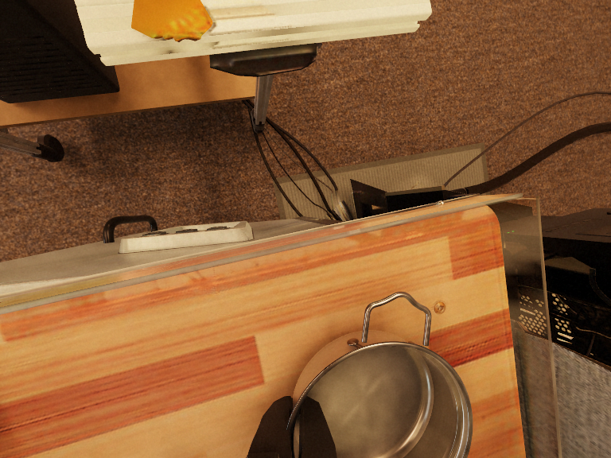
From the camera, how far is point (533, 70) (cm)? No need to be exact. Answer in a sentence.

The depth of point (533, 70) is 80 centimeters.

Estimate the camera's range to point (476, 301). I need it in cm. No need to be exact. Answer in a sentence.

The estimated depth of point (476, 301) from the camera is 19 centimeters.

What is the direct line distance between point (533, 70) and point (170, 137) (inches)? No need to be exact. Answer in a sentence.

Point (170, 137) lies at a distance from point (533, 70) of about 40 inches.

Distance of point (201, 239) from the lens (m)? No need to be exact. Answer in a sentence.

Along the camera's viewing axis, point (201, 239) is 0.25 meters out.

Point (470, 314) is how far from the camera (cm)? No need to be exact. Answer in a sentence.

The range from the camera to point (470, 314) is 19 centimeters.

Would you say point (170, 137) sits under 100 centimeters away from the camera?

Yes

